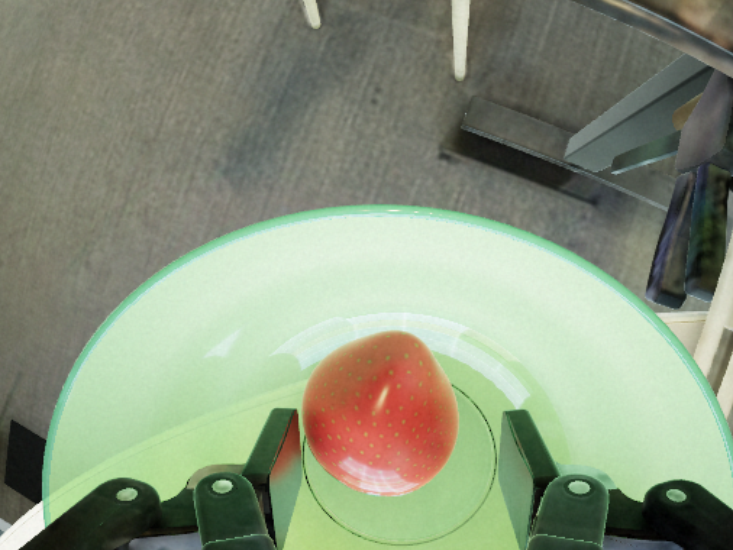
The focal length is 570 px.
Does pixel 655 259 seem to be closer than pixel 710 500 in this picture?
No

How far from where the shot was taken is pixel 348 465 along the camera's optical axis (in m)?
0.14

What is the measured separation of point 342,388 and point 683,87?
58.6 cm

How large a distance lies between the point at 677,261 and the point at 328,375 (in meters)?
0.22

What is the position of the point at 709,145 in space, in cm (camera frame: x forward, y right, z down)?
(25.3, 17.8, -6.9)

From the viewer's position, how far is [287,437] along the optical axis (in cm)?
12.9

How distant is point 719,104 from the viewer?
0.819 ft

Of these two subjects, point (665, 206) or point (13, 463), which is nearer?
point (665, 206)

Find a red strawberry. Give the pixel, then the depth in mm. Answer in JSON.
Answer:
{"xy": [378, 419], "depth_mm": 134}

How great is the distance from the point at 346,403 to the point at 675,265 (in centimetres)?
22.3

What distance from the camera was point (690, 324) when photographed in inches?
6.63

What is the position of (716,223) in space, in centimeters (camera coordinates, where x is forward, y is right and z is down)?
(24.4, 17.4, -2.6)

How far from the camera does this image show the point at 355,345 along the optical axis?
0.478 ft

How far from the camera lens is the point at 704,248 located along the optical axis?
23.7cm

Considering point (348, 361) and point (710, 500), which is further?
point (348, 361)

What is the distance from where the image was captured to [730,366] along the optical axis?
14.2cm

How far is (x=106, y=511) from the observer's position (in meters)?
0.09

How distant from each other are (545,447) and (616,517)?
0.03m
